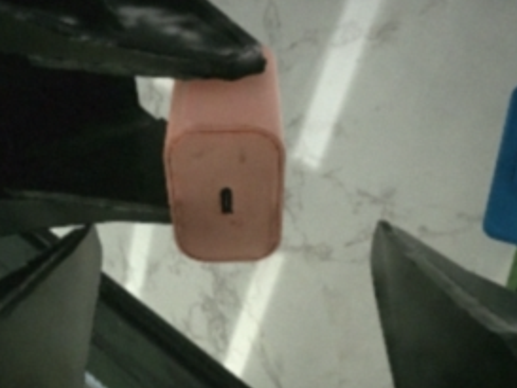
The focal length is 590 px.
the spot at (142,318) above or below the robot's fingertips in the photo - below
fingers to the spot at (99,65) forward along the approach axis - 3.2 cm
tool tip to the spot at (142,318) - 43.3 cm
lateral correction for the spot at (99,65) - left
